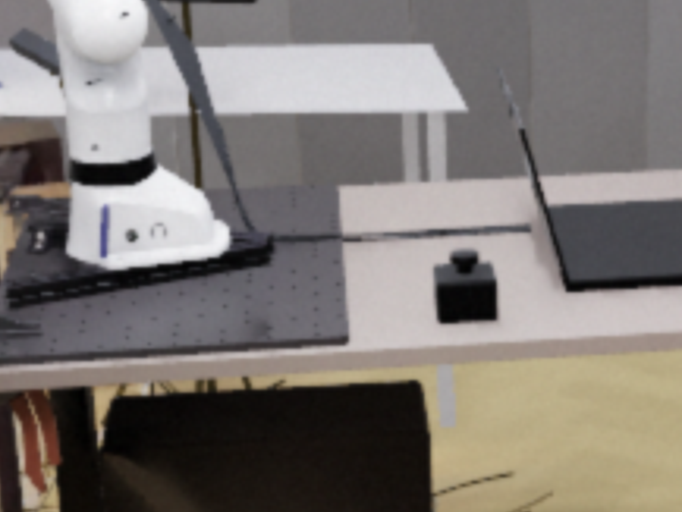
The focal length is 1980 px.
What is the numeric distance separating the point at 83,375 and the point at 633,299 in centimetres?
72.4

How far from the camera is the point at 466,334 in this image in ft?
8.404

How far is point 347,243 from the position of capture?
2923 millimetres

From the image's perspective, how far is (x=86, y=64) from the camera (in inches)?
107.91

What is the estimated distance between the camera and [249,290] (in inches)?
107.15

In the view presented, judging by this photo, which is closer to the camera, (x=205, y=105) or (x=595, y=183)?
(x=205, y=105)

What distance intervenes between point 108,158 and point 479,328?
55.9 cm

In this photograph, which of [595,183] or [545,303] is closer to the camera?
[545,303]

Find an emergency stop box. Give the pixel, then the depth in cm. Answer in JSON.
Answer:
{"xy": [457, 296], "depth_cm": 258.2}

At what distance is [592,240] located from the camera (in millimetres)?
2830

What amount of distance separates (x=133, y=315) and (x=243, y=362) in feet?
0.655

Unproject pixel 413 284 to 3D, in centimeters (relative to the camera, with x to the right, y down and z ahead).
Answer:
(9.9, 3.9, 274.7)

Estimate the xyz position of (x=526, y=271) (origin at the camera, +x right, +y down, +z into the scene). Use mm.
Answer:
(259, 23, 2772)

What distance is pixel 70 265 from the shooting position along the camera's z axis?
285.5 centimetres

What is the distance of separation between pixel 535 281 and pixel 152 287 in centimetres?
52.3

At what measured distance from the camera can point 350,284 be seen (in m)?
2.760

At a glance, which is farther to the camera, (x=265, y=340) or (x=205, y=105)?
(x=205, y=105)

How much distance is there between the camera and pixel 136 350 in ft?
8.342
